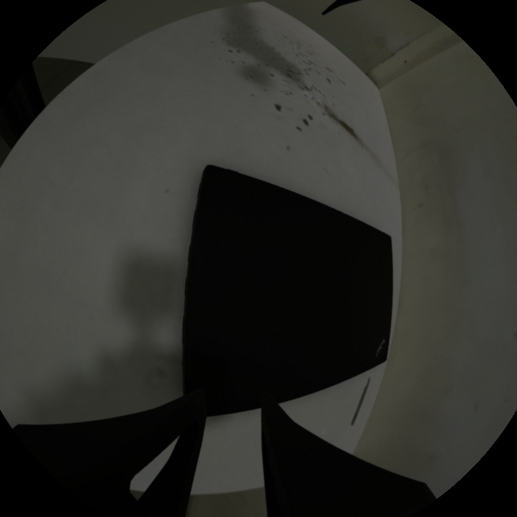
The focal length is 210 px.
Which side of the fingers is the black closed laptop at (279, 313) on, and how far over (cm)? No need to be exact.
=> It's 3 cm right.
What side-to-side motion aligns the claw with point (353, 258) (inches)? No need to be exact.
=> 5 in right, approximately.
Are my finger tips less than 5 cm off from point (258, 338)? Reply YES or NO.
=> NO
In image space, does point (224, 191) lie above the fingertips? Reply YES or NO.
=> YES.
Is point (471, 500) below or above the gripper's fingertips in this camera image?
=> In the camera image, point (471, 500) is below the gripper's fingertips.
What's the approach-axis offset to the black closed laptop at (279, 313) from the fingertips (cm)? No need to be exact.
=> About 10 cm, forward only.
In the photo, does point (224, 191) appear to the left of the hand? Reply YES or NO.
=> YES
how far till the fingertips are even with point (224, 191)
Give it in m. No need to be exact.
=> Roughly 0.09 m ahead of the tips.
